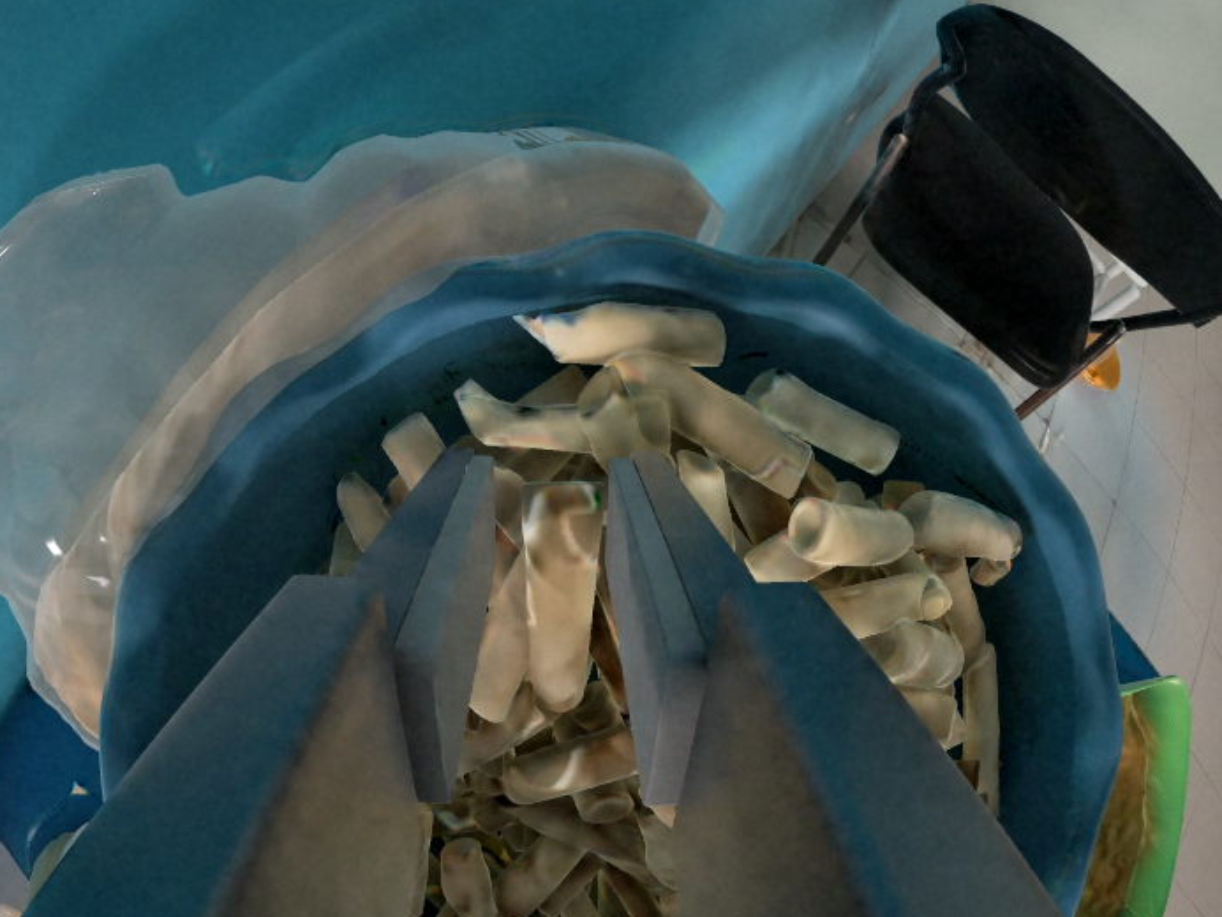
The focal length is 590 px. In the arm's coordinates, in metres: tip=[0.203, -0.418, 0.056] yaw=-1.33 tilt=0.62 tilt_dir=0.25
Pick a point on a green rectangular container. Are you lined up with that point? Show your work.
Green rectangular container: pixel (1159, 708)
Spot straight below the gripper: (551, 531)
Error right in the picture ≈ 0.245 m
Error up in the picture ≈ -0.071 m
Picture right, in the arm's axes = (cos(yaw), sin(yaw)) = (cos(-1.33), sin(-1.33)) = (0.238, -0.971)
Picture up, in the arm's axes = (-sin(yaw), cos(yaw)) = (0.971, 0.238)
Move = error right × picture right + error up × picture up = 0.245 × (0.238, -0.971) + (-0.071) × (0.971, 0.238) = (-0.011, -0.255) m
New position = tip + move = (0.203, -0.418) + (-0.011, -0.255) = (0.192, -0.673) m
Length of the move = √((-0.011)² + (-0.255)²) = 0.255 m
Lined up (within 0.02 m)? 0.255 ≥ 0.02, so no
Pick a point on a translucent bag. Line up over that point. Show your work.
Translucent bag: pixel (231, 304)
Spot straight below the gripper: (551, 531)
Error right in the picture ≈ -0.062 m
Error up in the picture ≈ 0.040 m
Picture right, in the arm's axes = (cos(yaw), sin(yaw)) = (cos(-1.33), sin(-1.33)) = (0.238, -0.971)
Picture up, in the arm's axes = (-sin(yaw), cos(yaw)) = (0.971, 0.238)
Move = error right × picture right + error up × picture up = -0.062 × (0.238, -0.971) + 0.040 × (0.971, 0.238) = (0.024, 0.070) m
New position = tip + move = (0.203, -0.418) + (0.024, 0.070) = (0.227, -0.348) m
Length of the move = √(0.024² + 0.070²) = 0.074 m
Lined up already (within 0.02 m)? 0.074 ≥ 0.02, so no
